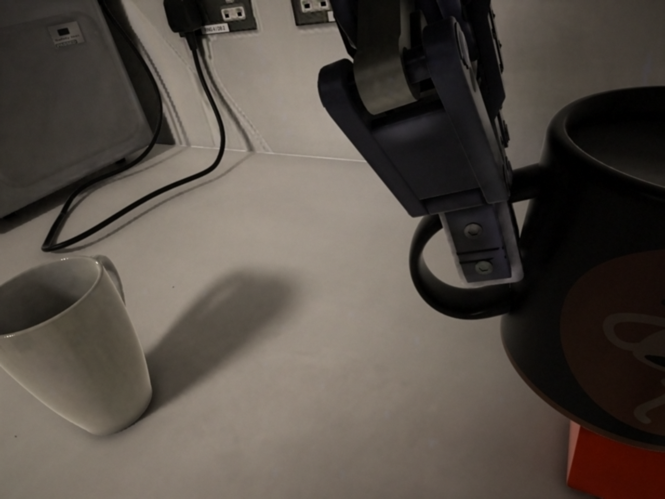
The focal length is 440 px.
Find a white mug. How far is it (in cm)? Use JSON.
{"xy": [66, 306], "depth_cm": 29.1}
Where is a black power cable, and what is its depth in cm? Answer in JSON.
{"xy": [186, 16], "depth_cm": 56.7}
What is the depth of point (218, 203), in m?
0.545
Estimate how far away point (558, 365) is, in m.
0.149
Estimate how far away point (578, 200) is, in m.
0.122
